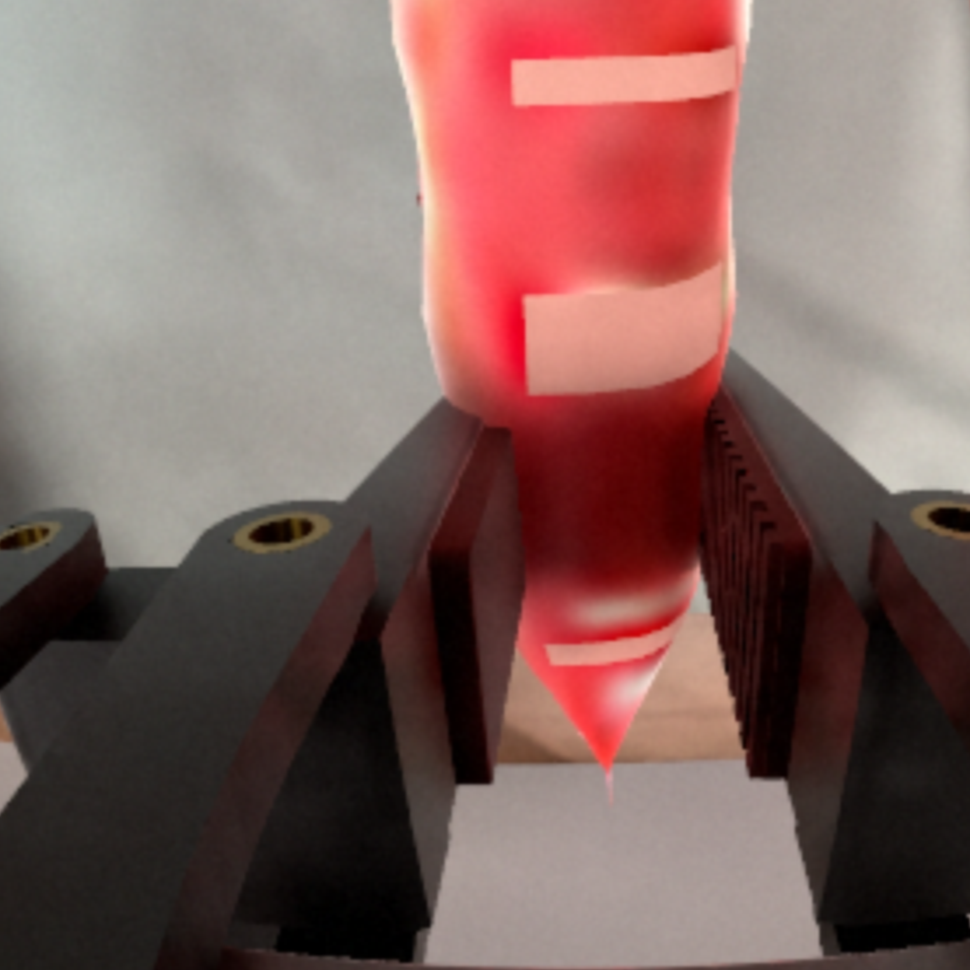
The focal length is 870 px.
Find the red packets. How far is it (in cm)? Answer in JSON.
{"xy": [530, 22], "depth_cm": 6.0}
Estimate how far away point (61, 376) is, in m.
0.21
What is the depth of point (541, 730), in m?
0.32
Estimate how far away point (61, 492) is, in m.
0.24
